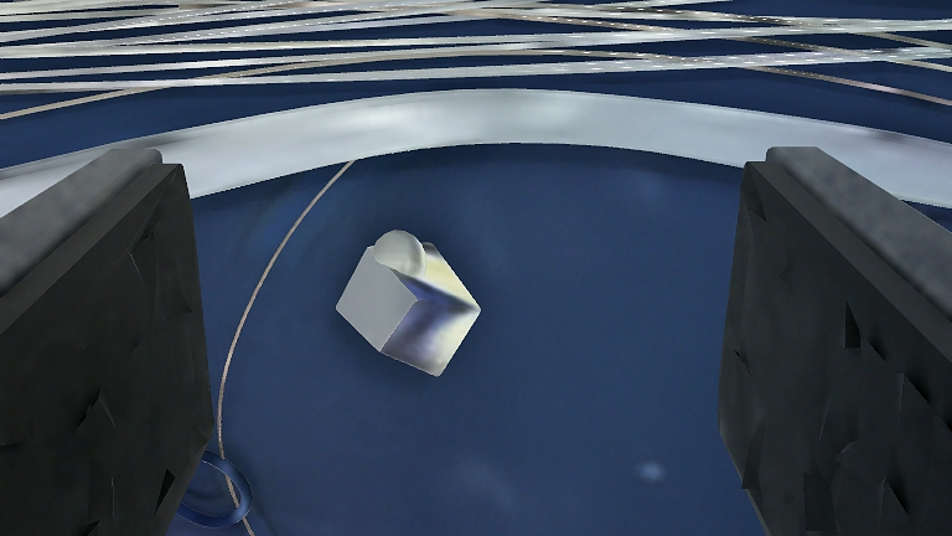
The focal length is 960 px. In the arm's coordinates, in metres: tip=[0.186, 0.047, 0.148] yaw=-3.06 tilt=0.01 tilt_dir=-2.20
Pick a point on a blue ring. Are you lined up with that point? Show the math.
Blue ring: pixel (220, 464)
Spot straight below the gripper: (464, 113)
Gap right in the picture ≈ -0.045 m
Gap up in the picture ≈ -0.066 m
Picture right, in the arm's axes = (cos(yaw), sin(yaw)) = (cos(-3.06), sin(-3.06)) = (-0.997, -0.082)
Picture up, in the arm's axes = (-sin(yaw), cos(yaw)) = (0.082, -0.997)
Move = gap right × picture right + gap up × picture up = -0.045 × (-0.997, -0.082) + (-0.066) × (0.082, -0.997) = (0.039, 0.069) m
Goal = tip + move = (0.186, 0.047) + (0.039, 0.069) = (0.225, 0.116) m
Distance to move = √(0.039² + 0.069²) = 0.079 m
Lined up (within 0.02 m)? 0.079 ≥ 0.02, so no
